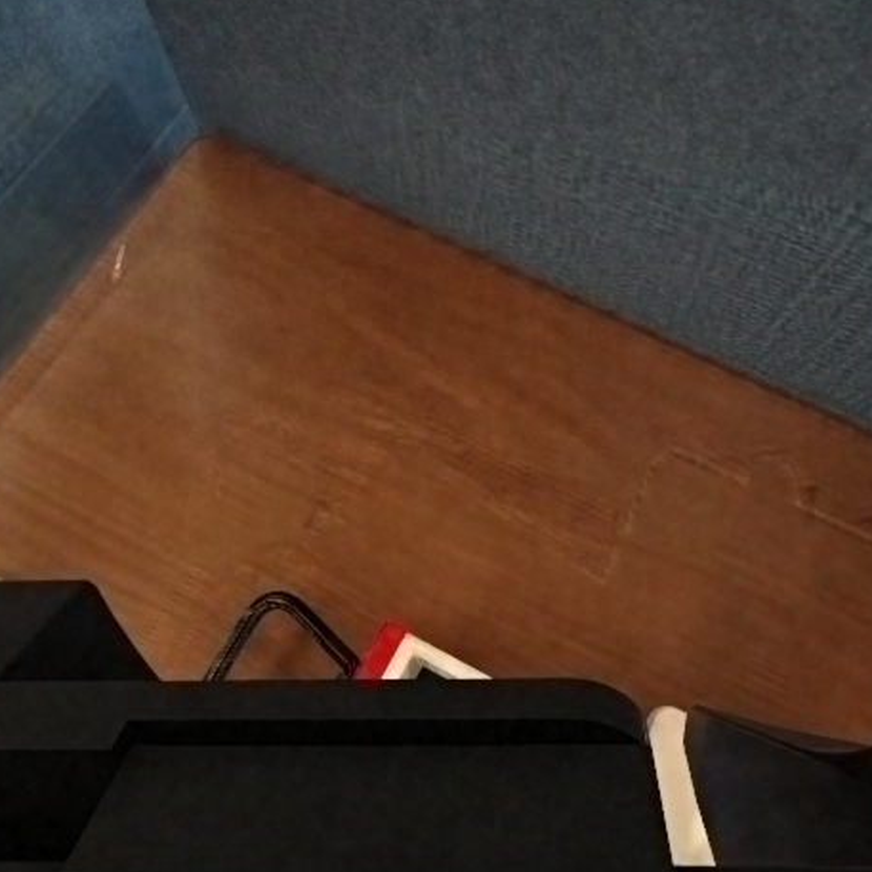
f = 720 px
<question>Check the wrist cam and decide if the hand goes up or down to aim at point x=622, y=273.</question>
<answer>up</answer>
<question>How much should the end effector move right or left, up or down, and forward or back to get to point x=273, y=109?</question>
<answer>left 0.152 metres, then up 0.097 metres, then forward 0.357 metres</answer>
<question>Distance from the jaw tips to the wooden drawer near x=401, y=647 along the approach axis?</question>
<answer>0.094 metres</answer>
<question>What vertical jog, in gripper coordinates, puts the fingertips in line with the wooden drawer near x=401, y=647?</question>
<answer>down 0.068 metres</answer>
